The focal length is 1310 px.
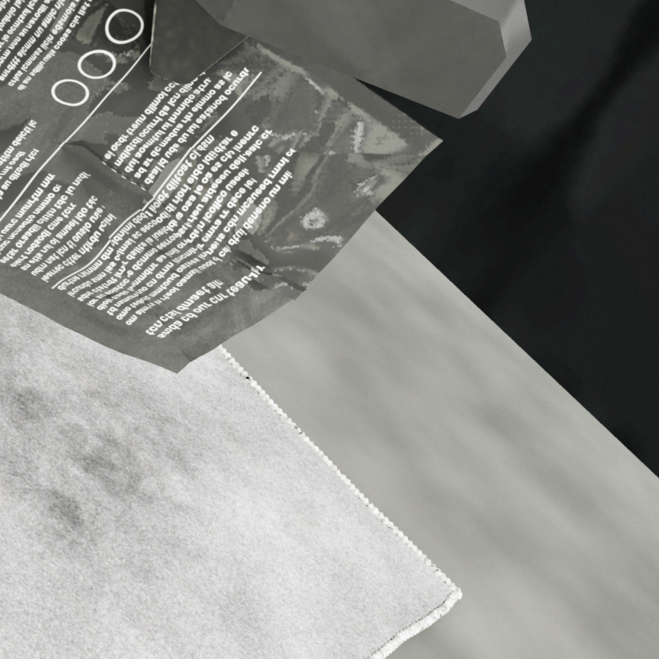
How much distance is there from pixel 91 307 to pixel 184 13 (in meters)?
0.12

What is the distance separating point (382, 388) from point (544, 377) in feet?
0.88

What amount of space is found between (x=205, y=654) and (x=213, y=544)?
0.207 feet

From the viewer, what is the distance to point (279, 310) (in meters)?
0.73

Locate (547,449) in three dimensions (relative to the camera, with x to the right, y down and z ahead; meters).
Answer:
(0.142, 0.078, 0.850)

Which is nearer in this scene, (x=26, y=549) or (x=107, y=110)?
(x=107, y=110)

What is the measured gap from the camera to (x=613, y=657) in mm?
660

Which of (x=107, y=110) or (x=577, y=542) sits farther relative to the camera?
(x=577, y=542)

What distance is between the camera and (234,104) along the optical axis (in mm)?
357

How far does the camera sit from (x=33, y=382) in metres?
0.50

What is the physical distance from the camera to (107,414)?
51.7cm

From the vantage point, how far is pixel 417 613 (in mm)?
555

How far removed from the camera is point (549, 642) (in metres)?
0.62

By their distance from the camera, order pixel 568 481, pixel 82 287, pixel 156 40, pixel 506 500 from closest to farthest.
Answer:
pixel 156 40
pixel 82 287
pixel 506 500
pixel 568 481

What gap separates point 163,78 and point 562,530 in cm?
48.5

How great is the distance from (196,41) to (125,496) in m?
0.21

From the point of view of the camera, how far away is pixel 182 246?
1.259 ft

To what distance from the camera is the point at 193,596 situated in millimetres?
457

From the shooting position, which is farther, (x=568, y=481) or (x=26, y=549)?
(x=568, y=481)

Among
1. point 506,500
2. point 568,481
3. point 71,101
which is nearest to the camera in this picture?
point 71,101

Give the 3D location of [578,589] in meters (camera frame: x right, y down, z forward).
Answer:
(0.133, 0.139, 0.699)

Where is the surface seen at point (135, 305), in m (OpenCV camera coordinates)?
(-0.061, -0.008, 0.412)

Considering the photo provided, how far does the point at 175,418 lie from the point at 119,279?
16.3 centimetres
